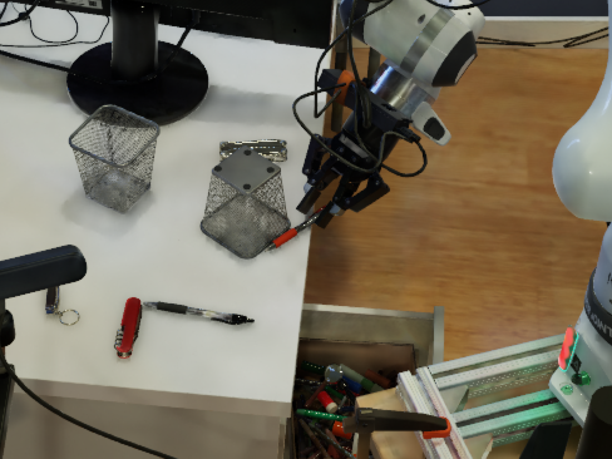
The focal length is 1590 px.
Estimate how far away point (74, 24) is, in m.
2.46
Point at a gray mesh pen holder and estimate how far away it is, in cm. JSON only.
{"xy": [109, 193], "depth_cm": 215.1}
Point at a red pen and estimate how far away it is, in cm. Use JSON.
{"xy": [285, 240], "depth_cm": 214.0}
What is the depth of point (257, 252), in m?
2.12
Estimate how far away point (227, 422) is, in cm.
209.8
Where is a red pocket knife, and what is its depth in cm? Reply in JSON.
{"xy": [136, 316], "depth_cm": 202.6}
